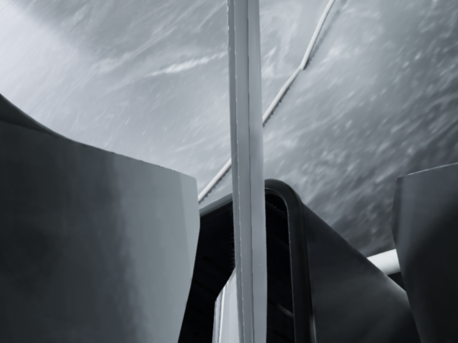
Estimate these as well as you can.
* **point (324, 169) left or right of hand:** right
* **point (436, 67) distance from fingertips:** 21.2 cm
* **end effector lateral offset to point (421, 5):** right 7.8 cm
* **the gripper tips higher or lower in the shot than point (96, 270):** higher
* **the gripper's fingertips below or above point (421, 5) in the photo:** below
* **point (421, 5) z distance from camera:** 35.0 cm
